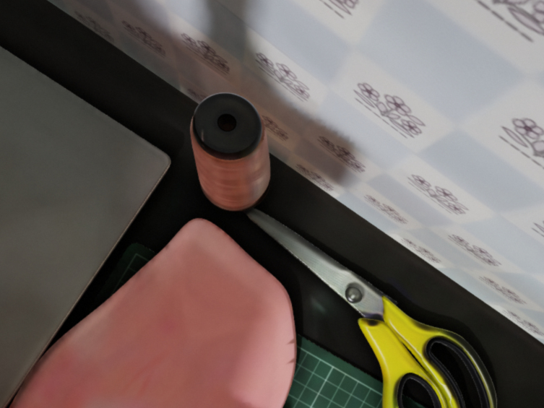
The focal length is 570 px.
depth reading for point (29, 21): 39.1 centimetres
depth at point (492, 35): 14.1 centimetres
viewer distance to the yellow handled scissors @ (380, 331): 37.8 centimetres
point (19, 406) depth estimate: 35.5 centimetres
nearer item, point (350, 22) vs point (151, 274): Point (350, 22)
